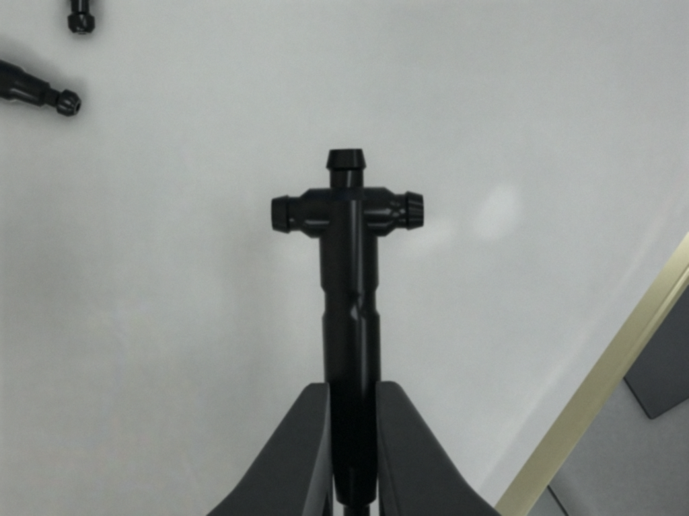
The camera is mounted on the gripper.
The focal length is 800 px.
pixel x=642, y=451/the loose black connector at x=64, y=100 farther from lens: pixel x=642, y=451
depth of pixel x=625, y=482 (cm): 92.3
pixel x=665, y=377 camera distance (cm): 90.1
lens-to-pixel x=373, y=451 distance (cm): 11.2
